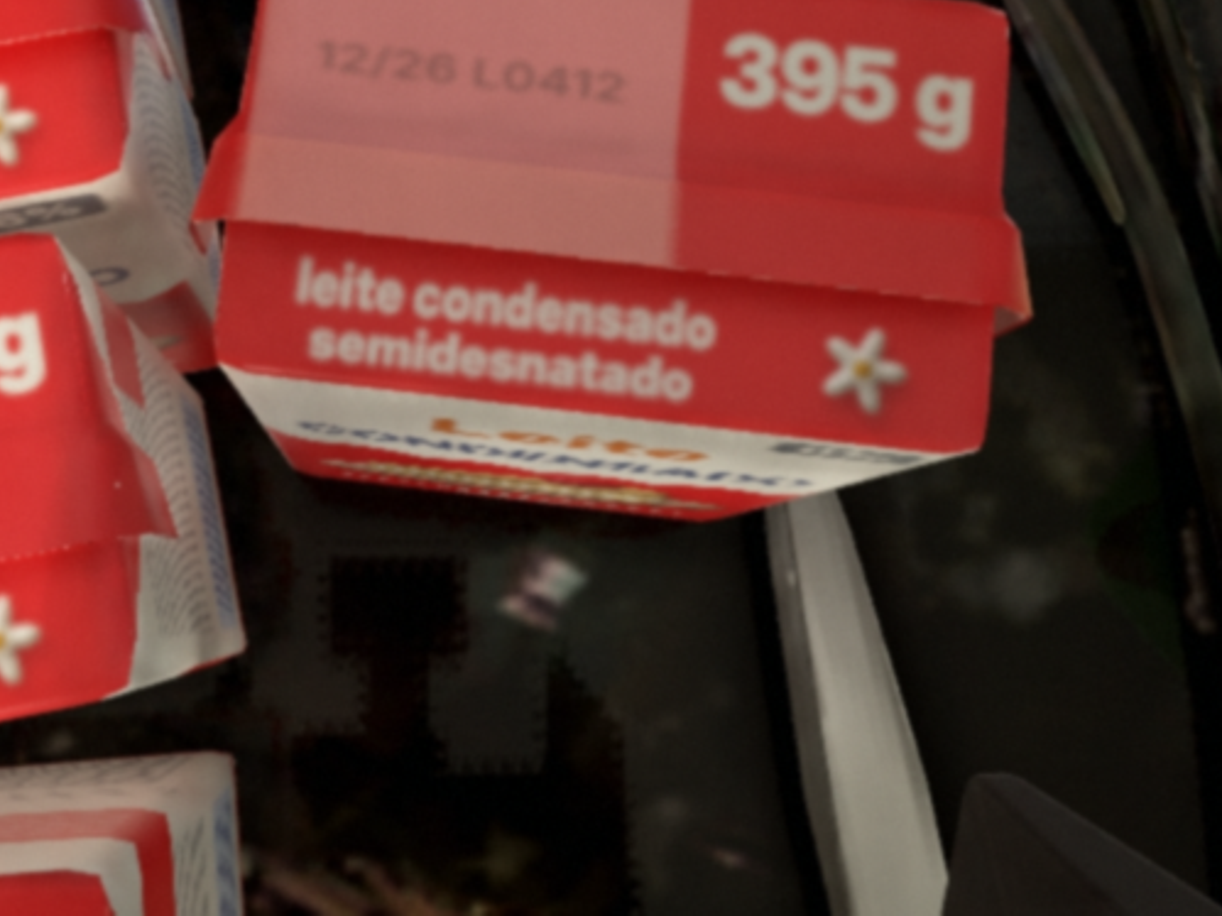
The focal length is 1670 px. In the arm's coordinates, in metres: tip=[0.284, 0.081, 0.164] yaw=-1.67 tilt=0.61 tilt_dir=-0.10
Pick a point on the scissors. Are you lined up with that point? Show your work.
Scissors: at (816, 562)
Where the gripper would land if lowered straight down: (400, 722)
Error right in the picture: about 0.060 m
Error up in the picture: about 0.023 m
Picture right, in the arm's axes = (cos(yaw), sin(yaw)) = (cos(-1.67), sin(-1.67)) = (-0.099, -0.995)
Picture up, in the arm's axes = (-sin(yaw), cos(yaw)) = (0.995, -0.099)
Move = error right * picture right + error up * picture up = 0.060 * (-0.099, -0.995) + 0.023 * (0.995, -0.099) = (0.017, -0.062) m
Target = tip + move = (0.284, 0.081) + (0.017, -0.062) = (0.301, 0.019) m
Length of the move = sqrt(0.017^2 + (-0.062)^2) = 0.064 m
Lined up (within 0.02 m)? 0.064 >= 0.02, so no
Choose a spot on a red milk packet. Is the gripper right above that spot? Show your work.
Red milk packet: at (828, 231)
Where the gripper would land if lowered straight down: (400, 722)
Error right in the picture: about 0.035 m
Error up in the picture: about 0.048 m
Picture right, in the arm's axes = (cos(yaw), sin(yaw)) = (cos(-1.67), sin(-1.67)) = (-0.099, -0.995)
Picture up, in the arm's axes = (-sin(yaw), cos(yaw)) = (0.995, -0.099)
Move = error right * picture right + error up * picture up = 0.035 * (-0.099, -0.995) + 0.048 * (0.995, -0.099) = (0.044, -0.040) m
Target = tip + move = (0.284, 0.081) + (0.044, -0.040) = (0.328, 0.041) m
Length of the move = sqrt(0.044^2 + (-0.040)^2) = 0.059 m
Lined up (within 0.02 m)? 0.059 >= 0.02, so no
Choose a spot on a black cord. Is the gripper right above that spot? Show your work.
Black cord: at (1203, 131)
Where the gripper would land if lowered straight down: (400, 722)
Error right in the picture: about 0.123 m
Error up in the picture: about 0.089 m
Picture right, in the arm's axes = (cos(yaw), sin(yaw)) = (cos(-1.67), sin(-1.67)) = (-0.099, -0.995)
Picture up, in the arm's axes = (-sin(yaw), cos(yaw)) = (0.995, -0.099)
Move = error right * picture right + error up * picture up = 0.123 * (-0.099, -0.995) + 0.089 * (0.995, -0.099) = (0.076, -0.131) m
Target = tip + move = (0.284, 0.081) + (0.076, -0.131) = (0.360, -0.050) m
Length of the move = sqrt(0.076^2 + (-0.131)^2) = 0.151 m
Lined up (within 0.02 m)? 0.151 >= 0.02, so no
